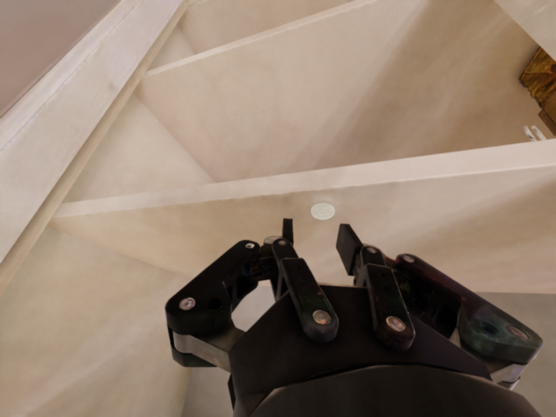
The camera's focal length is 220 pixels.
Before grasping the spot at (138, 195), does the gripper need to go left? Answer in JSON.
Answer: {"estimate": true}
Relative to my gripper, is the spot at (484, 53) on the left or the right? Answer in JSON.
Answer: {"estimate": "right"}
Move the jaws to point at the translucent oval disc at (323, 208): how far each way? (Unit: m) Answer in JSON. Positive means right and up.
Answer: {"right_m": 0.008, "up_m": 0.017}
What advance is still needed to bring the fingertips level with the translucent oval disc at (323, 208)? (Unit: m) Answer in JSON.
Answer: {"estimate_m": 0.007}
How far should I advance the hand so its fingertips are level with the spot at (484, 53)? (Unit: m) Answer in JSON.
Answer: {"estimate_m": 0.232}
